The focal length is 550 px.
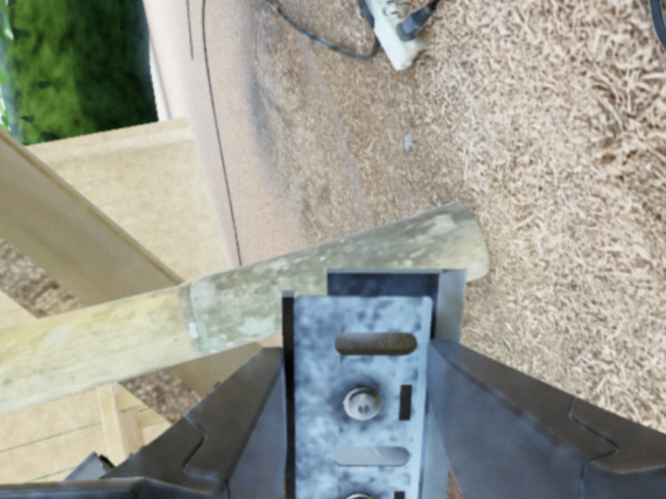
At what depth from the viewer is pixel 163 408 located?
0.553 m

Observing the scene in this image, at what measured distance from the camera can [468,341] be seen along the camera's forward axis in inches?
26.94

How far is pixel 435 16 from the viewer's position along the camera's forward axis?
52.4cm

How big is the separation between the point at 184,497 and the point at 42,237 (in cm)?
75.0

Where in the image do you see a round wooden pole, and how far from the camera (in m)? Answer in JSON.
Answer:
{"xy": [167, 332], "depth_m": 0.478}

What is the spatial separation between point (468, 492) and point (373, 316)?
1.37 inches

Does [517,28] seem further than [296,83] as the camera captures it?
No

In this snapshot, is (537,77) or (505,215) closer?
(537,77)

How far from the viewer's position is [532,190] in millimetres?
474

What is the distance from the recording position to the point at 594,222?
0.427m

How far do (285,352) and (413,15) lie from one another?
48.2 centimetres

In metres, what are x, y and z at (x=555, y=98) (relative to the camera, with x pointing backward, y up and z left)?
(-0.423, 0.111, -0.164)

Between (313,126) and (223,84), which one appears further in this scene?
(223,84)

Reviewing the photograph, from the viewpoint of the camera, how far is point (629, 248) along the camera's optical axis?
40.6 cm

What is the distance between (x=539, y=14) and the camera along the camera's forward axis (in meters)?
0.403

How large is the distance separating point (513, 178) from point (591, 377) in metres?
0.185

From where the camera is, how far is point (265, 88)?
4.105 feet

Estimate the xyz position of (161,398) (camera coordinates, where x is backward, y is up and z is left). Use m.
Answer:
(-0.556, -0.154, 0.178)
